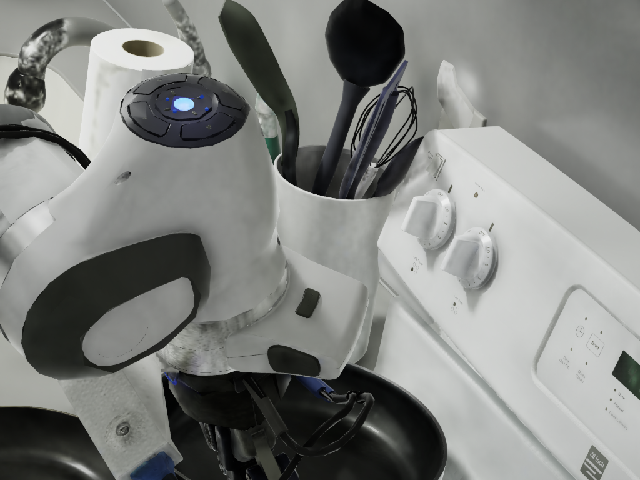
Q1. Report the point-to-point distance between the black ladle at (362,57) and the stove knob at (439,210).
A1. Around 0.19 m.

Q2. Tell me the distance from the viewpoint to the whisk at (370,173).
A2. Around 2.20 m.

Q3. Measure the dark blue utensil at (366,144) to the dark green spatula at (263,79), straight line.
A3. Around 0.14 m.

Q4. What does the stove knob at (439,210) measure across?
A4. Around 0.04 m.

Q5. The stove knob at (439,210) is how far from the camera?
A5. Around 2.06 m.

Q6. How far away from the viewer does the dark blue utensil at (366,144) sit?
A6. Around 2.11 m.

